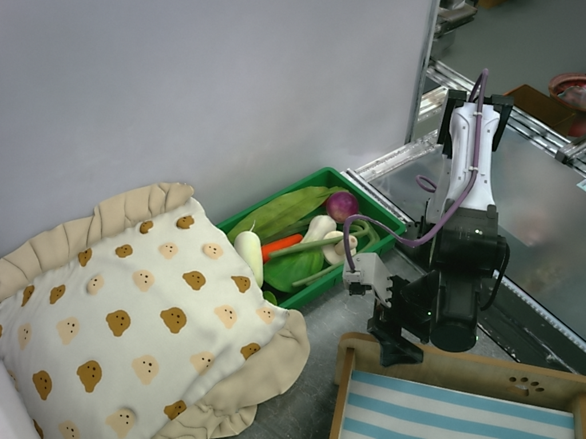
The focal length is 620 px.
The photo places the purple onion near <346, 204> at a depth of 49.7 inches.
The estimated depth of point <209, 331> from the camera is 38.1 inches.
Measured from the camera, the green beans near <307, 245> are 46.9 inches away.
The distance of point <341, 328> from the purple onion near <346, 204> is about 10.2 inches.
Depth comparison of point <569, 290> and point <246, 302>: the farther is point <569, 290>.
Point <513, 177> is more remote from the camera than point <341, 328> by 11.4 inches.
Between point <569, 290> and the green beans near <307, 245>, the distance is 20.5 inches.
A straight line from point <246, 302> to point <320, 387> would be 7.8 inches long.
